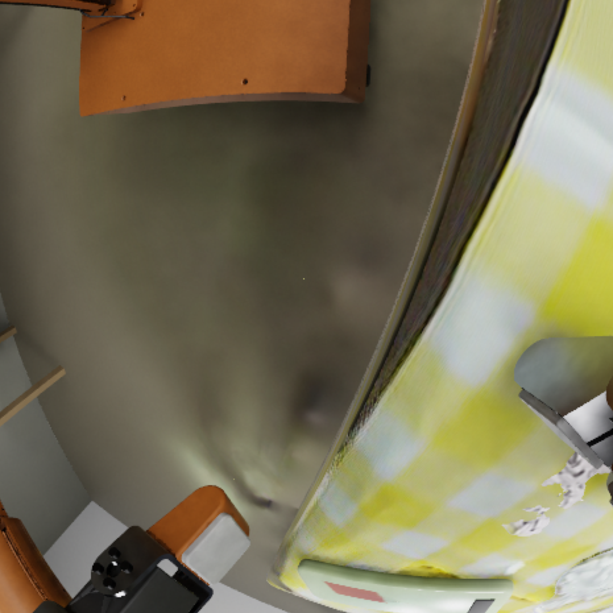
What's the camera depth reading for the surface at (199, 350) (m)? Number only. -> 1.26
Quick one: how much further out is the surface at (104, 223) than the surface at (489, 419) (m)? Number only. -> 1.05
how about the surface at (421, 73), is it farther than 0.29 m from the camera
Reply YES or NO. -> YES.
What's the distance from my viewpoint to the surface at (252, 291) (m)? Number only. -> 1.05
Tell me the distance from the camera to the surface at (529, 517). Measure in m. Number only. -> 0.12
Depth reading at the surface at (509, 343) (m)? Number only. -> 0.09
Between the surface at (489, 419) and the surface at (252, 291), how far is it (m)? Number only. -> 0.97
